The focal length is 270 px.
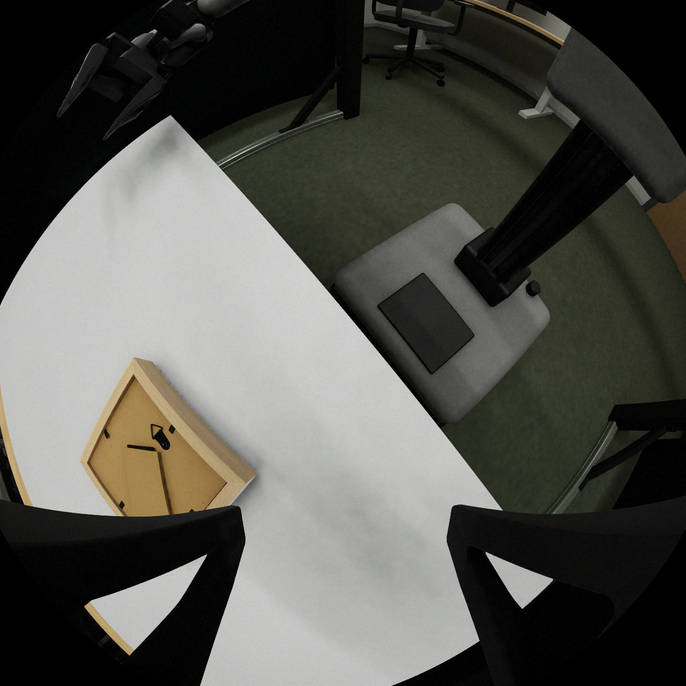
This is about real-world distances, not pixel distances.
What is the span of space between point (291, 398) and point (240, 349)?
0.051 m

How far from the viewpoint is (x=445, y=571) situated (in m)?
0.147

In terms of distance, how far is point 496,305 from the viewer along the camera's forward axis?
0.591 metres

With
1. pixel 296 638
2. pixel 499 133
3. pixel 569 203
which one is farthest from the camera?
pixel 499 133

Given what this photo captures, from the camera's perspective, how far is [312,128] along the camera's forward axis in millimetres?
993

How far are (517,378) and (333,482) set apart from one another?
0.847 meters

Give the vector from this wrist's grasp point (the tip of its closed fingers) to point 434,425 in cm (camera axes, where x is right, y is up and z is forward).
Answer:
(6.2, -0.2, 10.7)

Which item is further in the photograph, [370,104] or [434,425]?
[370,104]

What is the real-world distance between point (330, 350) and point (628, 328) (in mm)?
1582

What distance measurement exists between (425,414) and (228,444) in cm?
14.0

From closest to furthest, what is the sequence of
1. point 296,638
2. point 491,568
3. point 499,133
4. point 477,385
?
point 491,568
point 296,638
point 477,385
point 499,133

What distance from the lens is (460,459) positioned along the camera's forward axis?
16.7 centimetres

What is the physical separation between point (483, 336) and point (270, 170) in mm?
1017

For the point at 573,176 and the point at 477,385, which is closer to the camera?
the point at 573,176

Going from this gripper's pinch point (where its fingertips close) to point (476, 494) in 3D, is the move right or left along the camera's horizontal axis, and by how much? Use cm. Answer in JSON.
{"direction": "right", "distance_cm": 9.8}

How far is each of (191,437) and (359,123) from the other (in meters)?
1.443

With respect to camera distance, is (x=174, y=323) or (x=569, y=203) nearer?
(x=174, y=323)

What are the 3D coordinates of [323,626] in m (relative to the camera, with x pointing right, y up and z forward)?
(-0.016, -0.240, 0.135)

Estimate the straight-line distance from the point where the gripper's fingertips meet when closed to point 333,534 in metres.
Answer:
0.121

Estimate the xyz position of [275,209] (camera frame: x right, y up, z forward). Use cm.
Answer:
(-25.0, 49.7, 89.4)

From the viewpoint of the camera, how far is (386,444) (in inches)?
6.71

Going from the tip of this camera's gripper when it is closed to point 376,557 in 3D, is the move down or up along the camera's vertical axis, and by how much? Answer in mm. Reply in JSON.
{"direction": "down", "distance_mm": 101}

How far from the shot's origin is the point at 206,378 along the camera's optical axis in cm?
17.9

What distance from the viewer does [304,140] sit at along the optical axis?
3.221 ft

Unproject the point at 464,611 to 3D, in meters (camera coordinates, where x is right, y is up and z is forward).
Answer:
(0.109, -0.239, 0.135)

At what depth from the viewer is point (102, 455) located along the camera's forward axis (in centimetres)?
14.0

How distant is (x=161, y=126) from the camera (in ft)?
0.832
